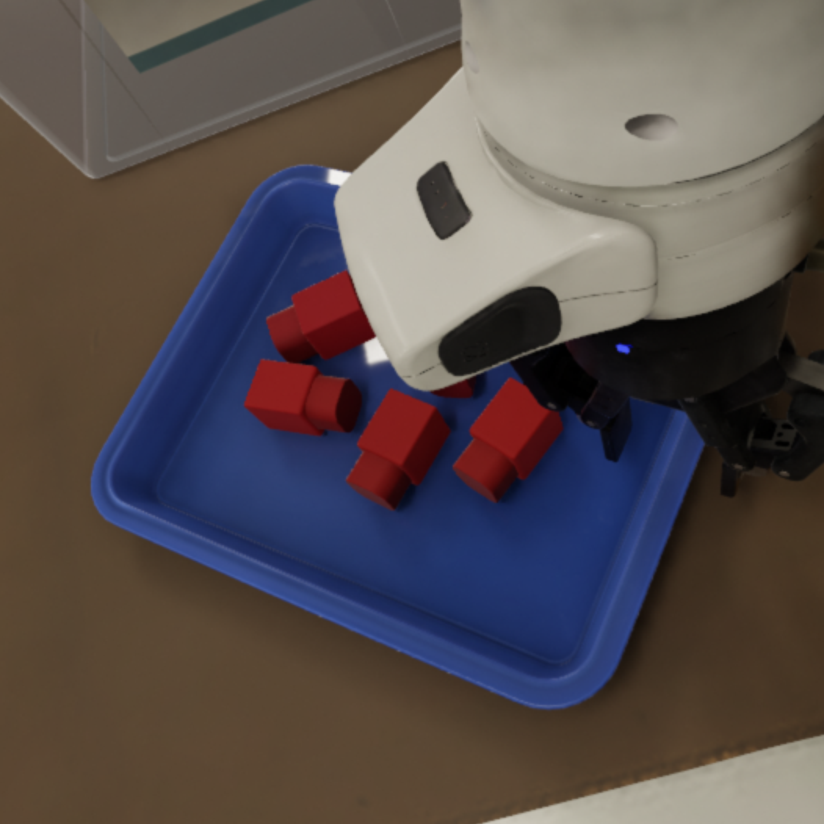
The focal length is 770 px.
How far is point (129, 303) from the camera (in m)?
0.548
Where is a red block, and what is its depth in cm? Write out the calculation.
Position in the image: (276, 384)
Edges: (249, 390), (359, 407)
Apparent size = √((359 - 249)² + (407 - 390)²) = 111 px
Actual size ≈ 6.5 cm
Depth = focal length × actual size / apparent size = 770 × 6.5 / 111 = 45.1 cm
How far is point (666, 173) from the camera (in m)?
0.151
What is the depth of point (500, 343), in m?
0.193
